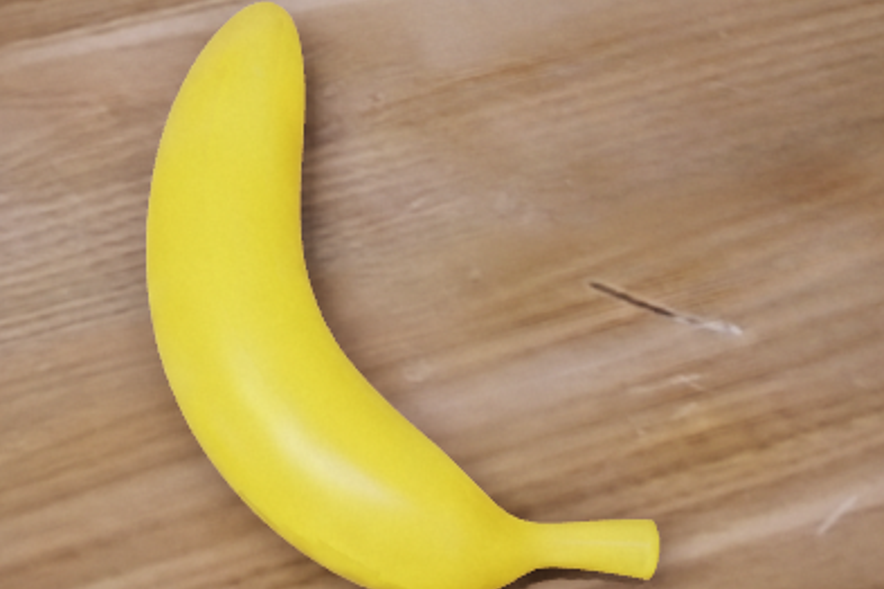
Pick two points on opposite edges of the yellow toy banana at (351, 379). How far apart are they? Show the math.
Actual size ≈ 13.2 cm
Edge pixels: (166, 121), (501, 588)
Size in pixels = √((501 - 166)² + (588 - 121)²) = 575 px
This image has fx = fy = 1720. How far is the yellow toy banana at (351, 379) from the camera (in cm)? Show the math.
Depth = focal length · actual size / size in pixels = 1720 · 13.2 / 575 = 39.5 cm
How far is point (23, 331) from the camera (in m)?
0.40
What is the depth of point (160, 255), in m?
0.38
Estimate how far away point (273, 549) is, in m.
0.38
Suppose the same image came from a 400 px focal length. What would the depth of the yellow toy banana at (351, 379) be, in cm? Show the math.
Depth = focal length · actual size / size in pixels = 400 · 13.2 / 575 = 9.2 cm
